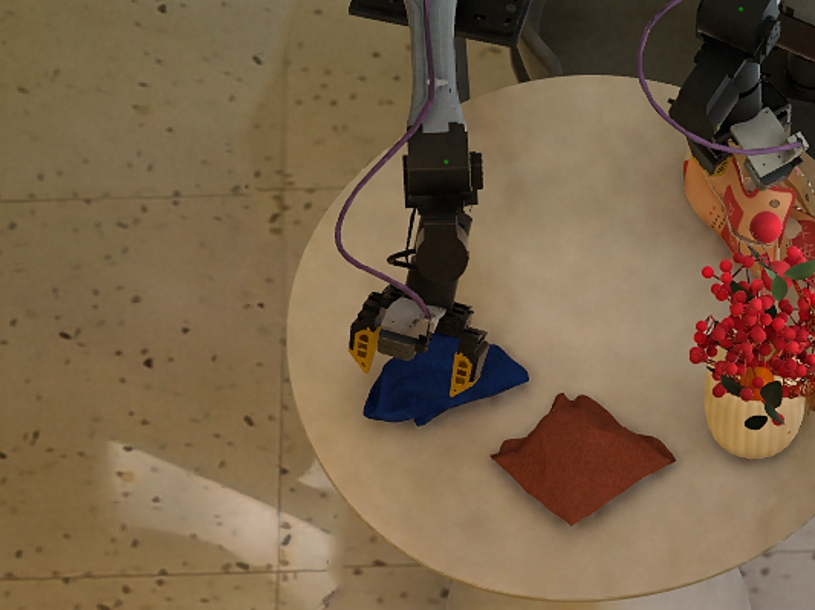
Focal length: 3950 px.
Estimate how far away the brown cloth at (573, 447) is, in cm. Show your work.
Real span ≈ 12.2 cm
Edges: (543, 417), (619, 493)
Span in the image = √((619 - 543)² + (493 - 417)²) = 107 px
Depth = focal length × real span / span in the image = 3950 × 12.2 / 107 = 450.4 cm
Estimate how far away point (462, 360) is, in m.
4.33
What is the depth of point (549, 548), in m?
4.37
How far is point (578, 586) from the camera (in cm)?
434.5
